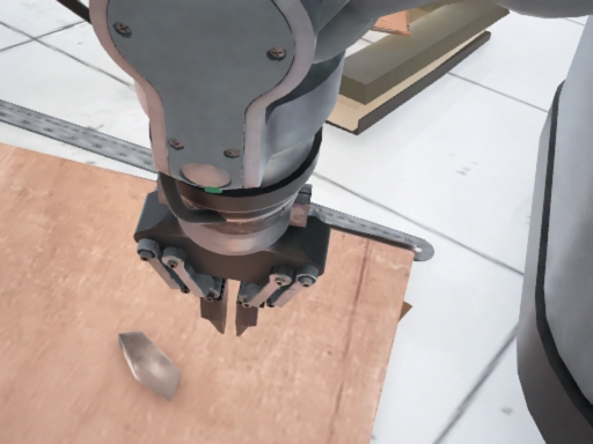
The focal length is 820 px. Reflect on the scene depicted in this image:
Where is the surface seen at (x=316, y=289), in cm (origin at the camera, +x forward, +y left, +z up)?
(62.0, -1.5, -5.1)

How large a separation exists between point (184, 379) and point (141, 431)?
0.05 metres

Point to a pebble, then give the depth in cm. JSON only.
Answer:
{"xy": [141, 361], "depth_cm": 52.2}

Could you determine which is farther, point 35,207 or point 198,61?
point 35,207

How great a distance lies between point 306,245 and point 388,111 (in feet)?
1.63

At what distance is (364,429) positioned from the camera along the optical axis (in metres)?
0.52

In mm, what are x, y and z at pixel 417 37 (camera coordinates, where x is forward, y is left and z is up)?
(896, -133, 203)

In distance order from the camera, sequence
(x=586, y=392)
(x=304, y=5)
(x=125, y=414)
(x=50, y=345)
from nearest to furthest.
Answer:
(x=304, y=5), (x=586, y=392), (x=125, y=414), (x=50, y=345)

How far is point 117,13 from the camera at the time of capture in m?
0.20

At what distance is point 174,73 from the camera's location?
214 millimetres

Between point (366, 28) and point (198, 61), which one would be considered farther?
point (366, 28)

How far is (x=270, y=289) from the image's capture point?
401 millimetres

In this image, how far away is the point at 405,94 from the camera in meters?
0.88

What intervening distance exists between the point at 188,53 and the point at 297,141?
8.4 cm

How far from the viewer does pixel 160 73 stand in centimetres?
21.6

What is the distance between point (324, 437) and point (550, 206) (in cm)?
23.1

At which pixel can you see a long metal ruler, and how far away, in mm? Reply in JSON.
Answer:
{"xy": [116, 146], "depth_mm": 750}

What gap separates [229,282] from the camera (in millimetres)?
614

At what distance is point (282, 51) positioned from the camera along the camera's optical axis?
0.669 ft
